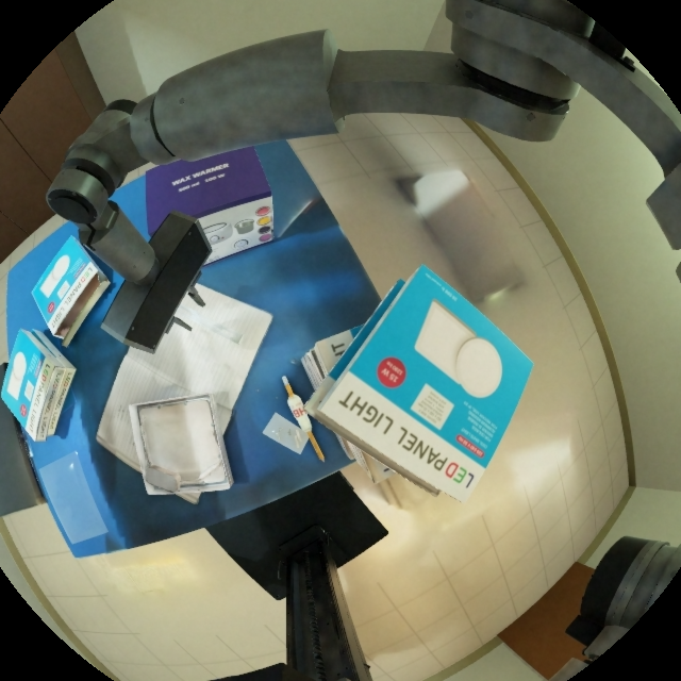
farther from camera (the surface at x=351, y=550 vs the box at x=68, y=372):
the surface at x=351, y=550
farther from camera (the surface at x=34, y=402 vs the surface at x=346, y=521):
the surface at x=346, y=521
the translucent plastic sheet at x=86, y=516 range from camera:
33.2 cm
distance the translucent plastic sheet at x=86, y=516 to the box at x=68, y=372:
30.7 cm
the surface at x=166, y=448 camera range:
40.4 cm
